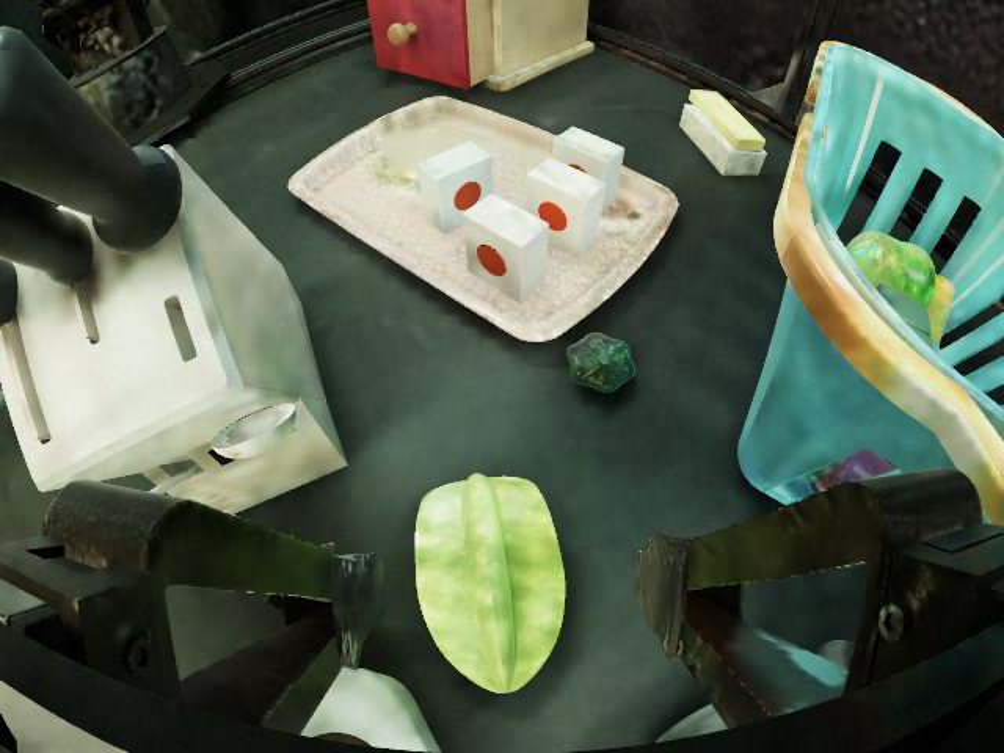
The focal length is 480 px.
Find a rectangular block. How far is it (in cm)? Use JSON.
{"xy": [733, 146], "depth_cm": 27.9}
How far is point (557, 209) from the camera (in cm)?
22.9
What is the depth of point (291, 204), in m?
0.284
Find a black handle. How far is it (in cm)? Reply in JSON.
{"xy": [52, 141], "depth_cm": 4.2}
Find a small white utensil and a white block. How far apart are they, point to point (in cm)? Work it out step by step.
Small white utensil: at (259, 422), depth: about 11.1 cm
White block: at (559, 195), depth: about 22.2 cm
Difference across the image: about 13.4 cm
Depth difference = 22.2 - 11.1 = 11.1 cm
Total distance = sqrt(difference across the image^2 + depth difference^2) = sqrt(13.4^2 + 11.1^2) = 17.4 cm
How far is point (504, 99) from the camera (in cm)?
34.9
